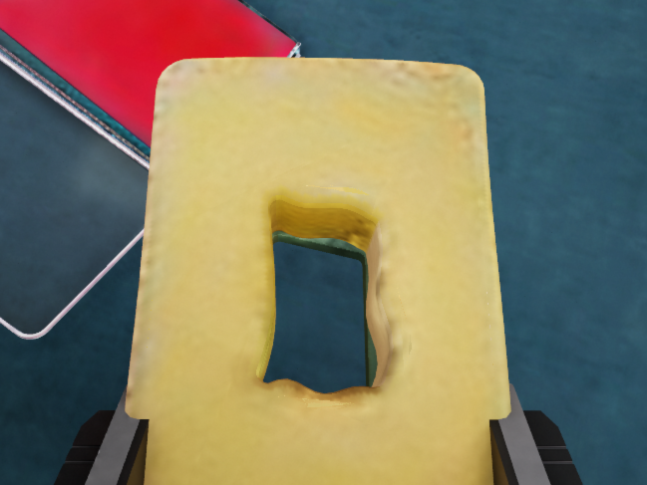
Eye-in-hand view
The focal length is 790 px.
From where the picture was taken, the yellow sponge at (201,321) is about 14.7 cm away.
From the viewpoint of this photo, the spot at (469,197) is 15.6 cm away.
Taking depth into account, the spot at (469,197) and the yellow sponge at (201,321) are 5.7 cm apart.
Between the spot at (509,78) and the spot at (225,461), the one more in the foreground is the spot at (225,461).
